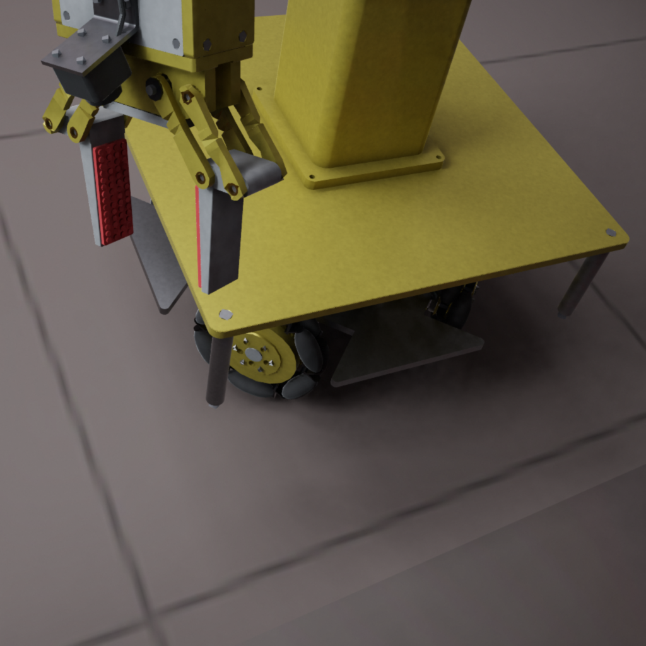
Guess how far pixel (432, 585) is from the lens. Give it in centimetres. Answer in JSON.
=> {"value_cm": 95.0}
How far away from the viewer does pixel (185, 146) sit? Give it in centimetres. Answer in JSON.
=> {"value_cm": 38.6}
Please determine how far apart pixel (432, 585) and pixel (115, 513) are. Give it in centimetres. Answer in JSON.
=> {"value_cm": 36.5}
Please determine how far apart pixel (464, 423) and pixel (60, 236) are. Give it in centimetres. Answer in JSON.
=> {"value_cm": 61.9}
